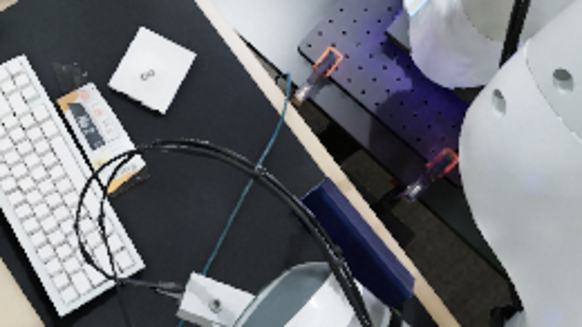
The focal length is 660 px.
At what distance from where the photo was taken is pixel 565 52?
30.7 cm

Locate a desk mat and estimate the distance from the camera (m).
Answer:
[220, 97], 0.892 m

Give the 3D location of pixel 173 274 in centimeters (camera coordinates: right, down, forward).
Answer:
(-15.1, 14.0, 83.8)

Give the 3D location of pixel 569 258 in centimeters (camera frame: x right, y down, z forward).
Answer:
(13.1, 4.4, 33.7)

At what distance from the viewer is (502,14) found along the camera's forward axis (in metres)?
0.761

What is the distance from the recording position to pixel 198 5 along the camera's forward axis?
90.9cm

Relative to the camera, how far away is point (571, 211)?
0.318 metres

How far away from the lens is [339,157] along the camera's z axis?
1402 millimetres

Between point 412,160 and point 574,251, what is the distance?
2.082 ft

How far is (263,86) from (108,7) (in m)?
0.241

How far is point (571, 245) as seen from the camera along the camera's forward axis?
13.01 inches

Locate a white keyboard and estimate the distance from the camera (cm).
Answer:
(30, 195), 78.2 cm

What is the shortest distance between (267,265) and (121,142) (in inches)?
9.76

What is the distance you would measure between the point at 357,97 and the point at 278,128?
0.132 m

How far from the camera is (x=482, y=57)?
86.4cm

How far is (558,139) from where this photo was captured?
1.009ft
